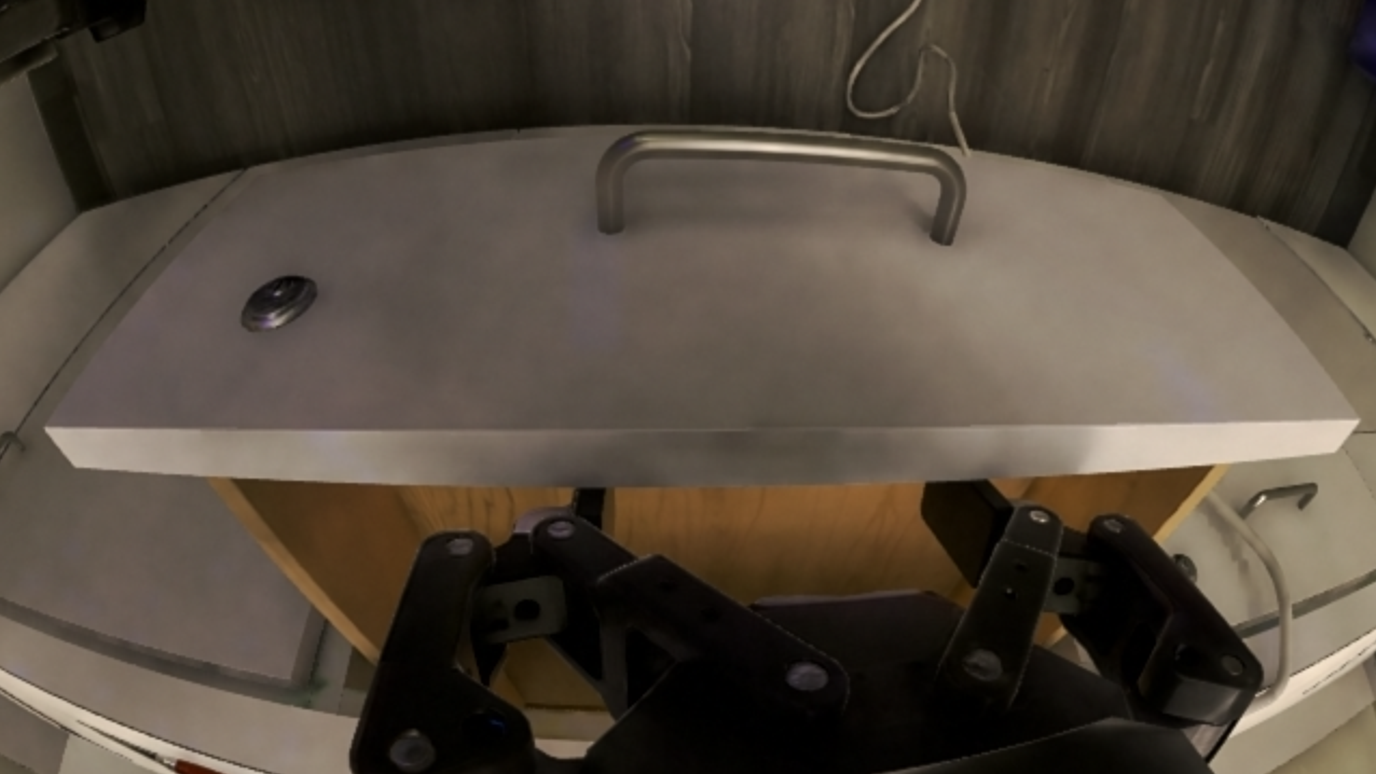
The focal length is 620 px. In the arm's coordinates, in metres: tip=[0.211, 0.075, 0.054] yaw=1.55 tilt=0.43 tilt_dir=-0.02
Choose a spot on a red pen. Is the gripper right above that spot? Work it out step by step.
Red pen: at (193, 770)
Going straight down, the gripper lands at: (742, 302)
Error right in the image ≈ -0.318 m
Error up in the image ≈ -0.206 m
Image right, in the arm's axes = (cos(yaw), sin(yaw)) = (cos(1.55), sin(1.55)) = (0.021, 1.000)
Image up, in the arm's axes = (-sin(yaw), cos(yaw)) = (-1.000, 0.021)
Move = error right × image right + error up × image up = -0.318 × (0.021, 1.000) + (-0.206) × (-1.000, 0.021) = (0.199, -0.322) m
New position = tip + move = (0.211, 0.075) + (0.199, -0.322) = (0.410, -0.247) m
Distance to move = √(0.199² + (-0.322)²) = 0.379 m
Lined up (within 0.02 m)? 0.379 ≥ 0.02, so no
